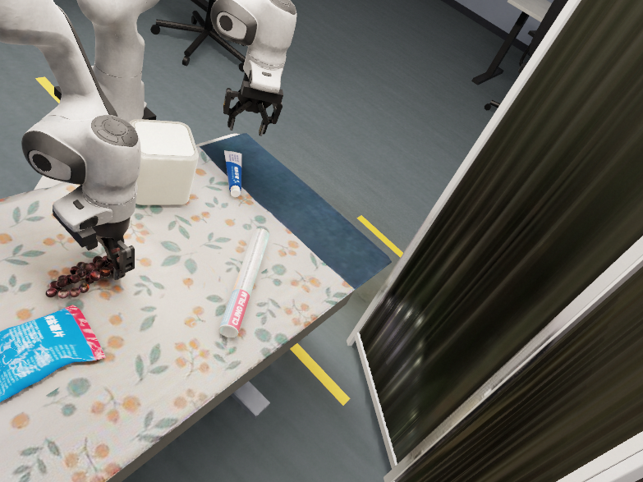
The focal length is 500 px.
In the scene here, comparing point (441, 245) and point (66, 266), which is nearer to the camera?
point (66, 266)

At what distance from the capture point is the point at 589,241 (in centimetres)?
101.3

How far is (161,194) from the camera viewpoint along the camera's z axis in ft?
3.907

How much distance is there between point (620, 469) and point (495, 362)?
33.16 inches

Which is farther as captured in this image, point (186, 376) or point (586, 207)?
point (586, 207)

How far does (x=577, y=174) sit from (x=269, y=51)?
71.5 centimetres

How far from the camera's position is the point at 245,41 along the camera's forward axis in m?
1.077

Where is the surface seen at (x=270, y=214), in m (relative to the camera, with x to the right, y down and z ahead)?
(-0.133, -0.070, 1.325)

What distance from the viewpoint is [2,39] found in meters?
0.700

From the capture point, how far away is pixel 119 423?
0.860 meters

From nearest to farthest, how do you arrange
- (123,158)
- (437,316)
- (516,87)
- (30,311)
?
1. (123,158)
2. (30,311)
3. (516,87)
4. (437,316)

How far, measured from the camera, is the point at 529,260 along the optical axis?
1.161m

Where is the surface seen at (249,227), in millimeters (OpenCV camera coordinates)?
(-180, -34, 1267)

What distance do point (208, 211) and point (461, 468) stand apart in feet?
2.648

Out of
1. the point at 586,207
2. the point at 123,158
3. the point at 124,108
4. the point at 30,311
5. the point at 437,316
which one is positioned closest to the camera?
the point at 123,158

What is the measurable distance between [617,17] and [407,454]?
1.317 m

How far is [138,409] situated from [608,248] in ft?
3.039

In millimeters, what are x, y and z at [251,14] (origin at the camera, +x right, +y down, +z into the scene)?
(-147, -478, 1050)

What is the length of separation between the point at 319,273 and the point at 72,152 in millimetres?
619

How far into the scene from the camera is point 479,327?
4.303 feet

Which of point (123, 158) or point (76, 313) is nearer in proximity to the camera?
point (123, 158)

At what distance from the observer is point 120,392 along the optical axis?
35.23 inches

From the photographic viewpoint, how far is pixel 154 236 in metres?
1.151
